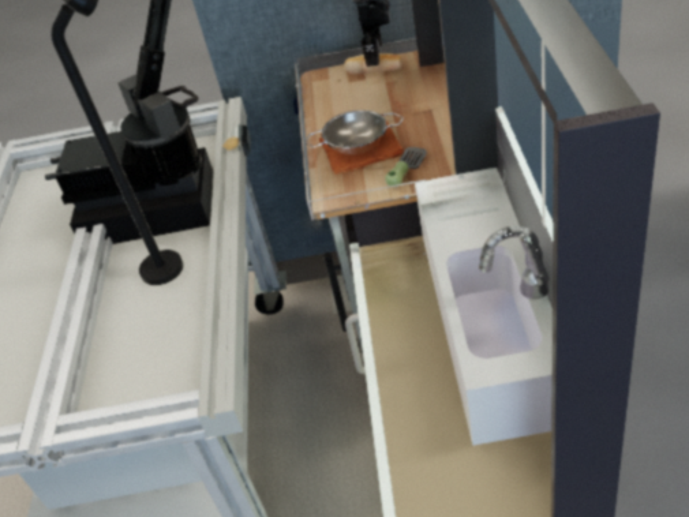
Seen from the camera, the silver metal pan at x=351, y=141 lies at a depth of 114.8 cm.
From the lens, the spatula at x=393, y=180 is about 104.8 cm away.
From the camera's viewpoint, the closer of the point at x=467, y=131 and the point at x=364, y=427 is the point at x=467, y=131.
The point at x=250, y=347 lies at roughly 159.6 cm from the camera.
From where the picture was taken, the point at x=607, y=74 is about 49.8 cm away.
